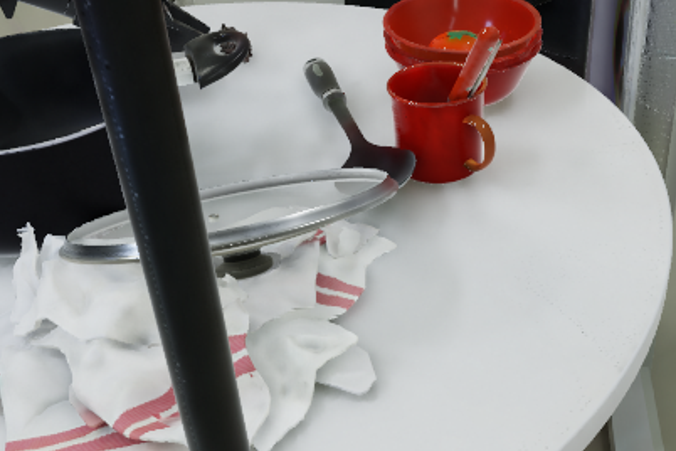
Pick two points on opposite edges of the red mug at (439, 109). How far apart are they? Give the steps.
True span ≈ 11.5 cm
Edge pixels: (433, 62), (450, 182)
Span in pixels = sqrt((450 - 433)^2 + (182 - 62)^2) = 121 px
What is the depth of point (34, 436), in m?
0.53
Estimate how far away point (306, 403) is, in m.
0.53
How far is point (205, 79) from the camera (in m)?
0.73
